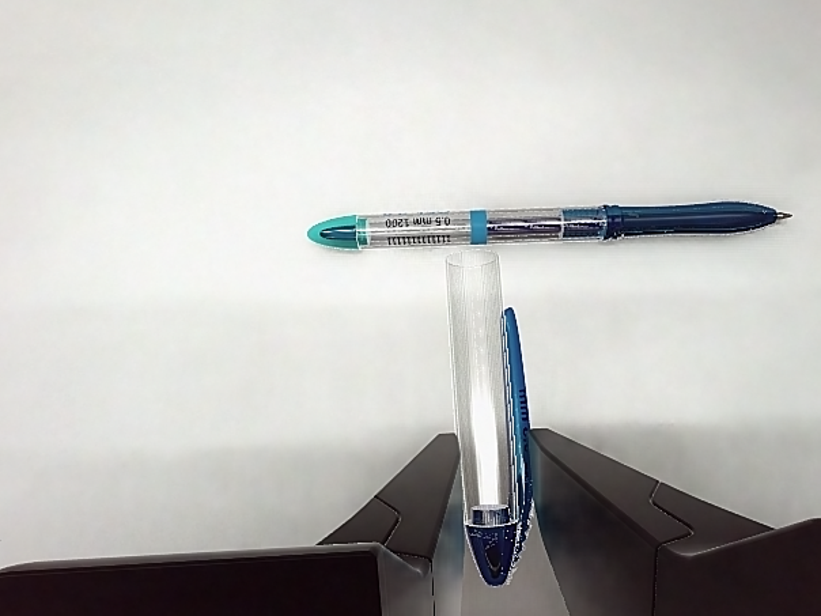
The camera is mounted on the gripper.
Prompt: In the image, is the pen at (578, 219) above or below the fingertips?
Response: The pen at (578, 219) appears above the fingertips in the image.

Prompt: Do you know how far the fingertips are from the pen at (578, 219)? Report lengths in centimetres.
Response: I'd put it at 7.4 centimetres.

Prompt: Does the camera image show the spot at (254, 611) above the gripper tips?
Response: No.

